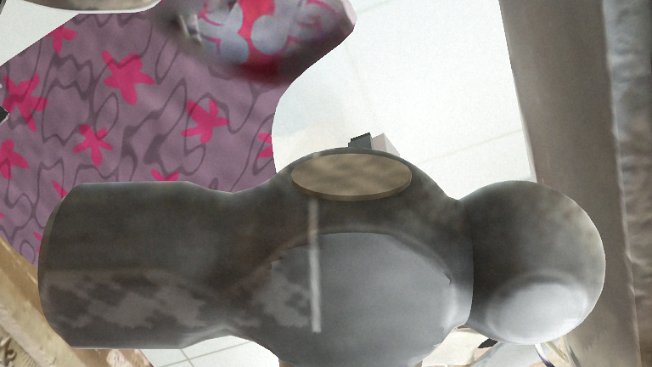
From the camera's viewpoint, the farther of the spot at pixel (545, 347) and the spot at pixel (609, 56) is the spot at pixel (545, 347).
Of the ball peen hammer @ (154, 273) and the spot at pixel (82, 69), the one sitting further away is the spot at pixel (82, 69).
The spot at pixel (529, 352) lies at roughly 43.1 in from the camera.
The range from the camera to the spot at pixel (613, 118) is 7.1 in.
